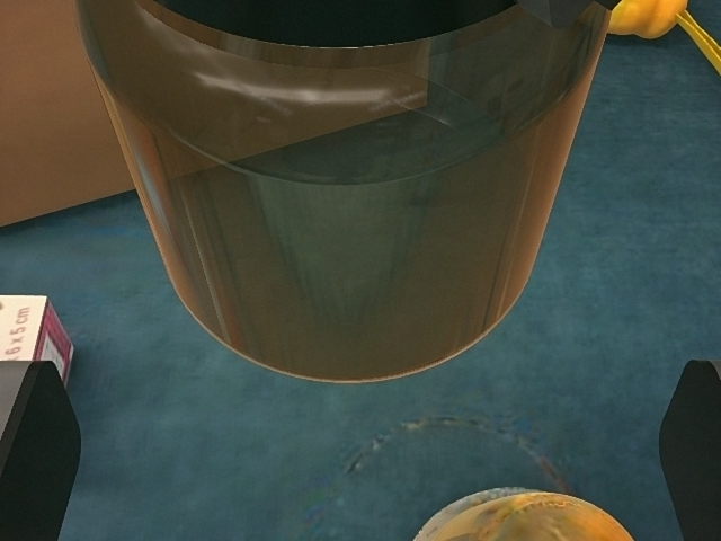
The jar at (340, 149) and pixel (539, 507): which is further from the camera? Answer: pixel (539, 507)
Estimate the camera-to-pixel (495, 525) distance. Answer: 10.7 inches
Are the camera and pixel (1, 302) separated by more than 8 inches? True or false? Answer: true
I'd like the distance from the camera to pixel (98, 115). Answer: 13.8 inches
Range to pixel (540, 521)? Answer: 10.7 inches
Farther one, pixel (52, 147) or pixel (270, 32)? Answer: pixel (52, 147)
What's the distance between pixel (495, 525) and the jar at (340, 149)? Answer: 8.0 inches
